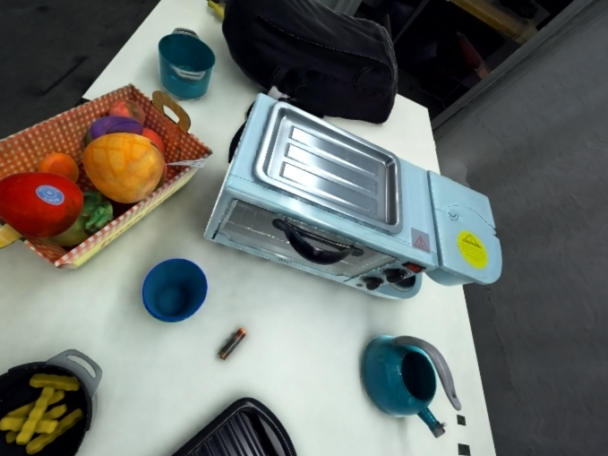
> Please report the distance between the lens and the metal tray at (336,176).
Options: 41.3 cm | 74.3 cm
41.3 cm
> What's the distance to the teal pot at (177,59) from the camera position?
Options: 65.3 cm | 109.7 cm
65.3 cm
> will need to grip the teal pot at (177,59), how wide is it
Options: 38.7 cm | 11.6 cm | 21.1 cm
11.6 cm
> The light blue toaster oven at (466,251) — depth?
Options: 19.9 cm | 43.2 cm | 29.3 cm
43.2 cm
